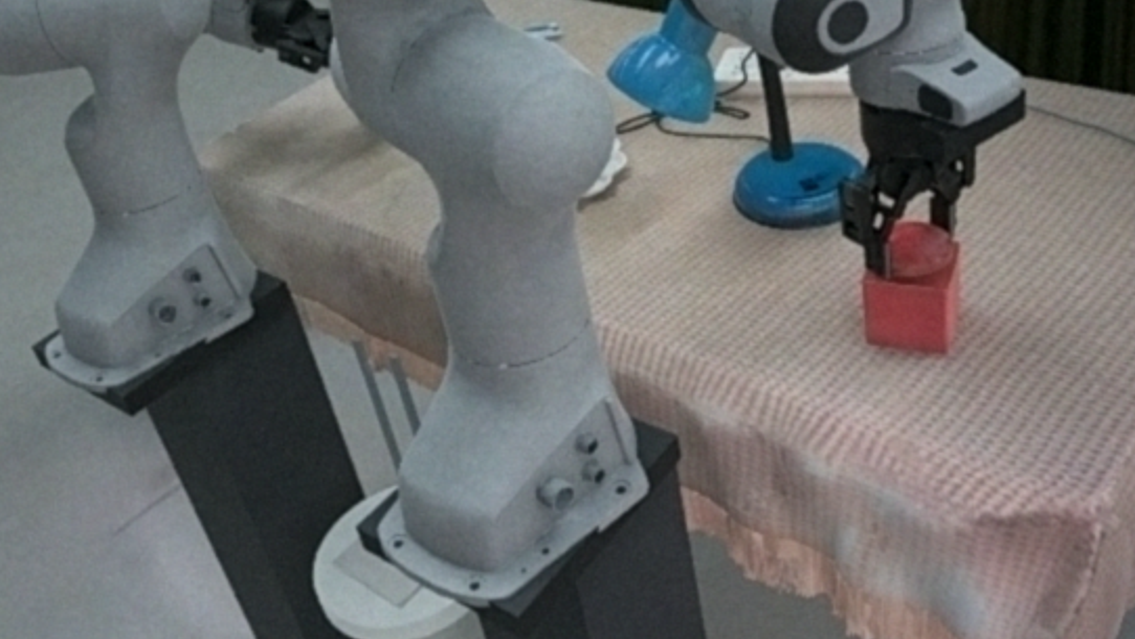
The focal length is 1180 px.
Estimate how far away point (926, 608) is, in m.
0.99
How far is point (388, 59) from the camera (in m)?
0.77
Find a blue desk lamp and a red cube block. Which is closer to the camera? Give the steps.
Blue desk lamp: pixel (792, 179), depth ≈ 124.6 cm
Red cube block: pixel (907, 323), depth ≈ 101.5 cm
Comparison: 101.5 < 124.6
Answer: red cube block
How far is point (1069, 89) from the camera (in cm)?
136.6
